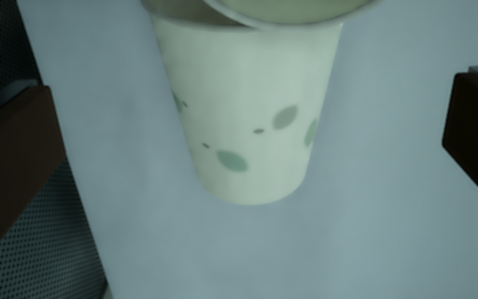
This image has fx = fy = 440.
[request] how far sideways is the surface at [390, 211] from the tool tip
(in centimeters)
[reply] 8.5 cm right.
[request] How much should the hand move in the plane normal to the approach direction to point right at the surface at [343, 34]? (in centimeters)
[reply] 4.4 cm right, 1.2 cm down.
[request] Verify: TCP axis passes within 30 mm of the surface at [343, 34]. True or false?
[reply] False.
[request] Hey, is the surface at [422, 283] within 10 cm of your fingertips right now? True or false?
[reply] False.
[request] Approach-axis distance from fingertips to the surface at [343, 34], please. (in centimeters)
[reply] 12.6 cm.
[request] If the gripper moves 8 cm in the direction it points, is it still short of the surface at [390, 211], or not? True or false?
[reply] True.
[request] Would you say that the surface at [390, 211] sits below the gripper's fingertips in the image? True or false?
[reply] True.
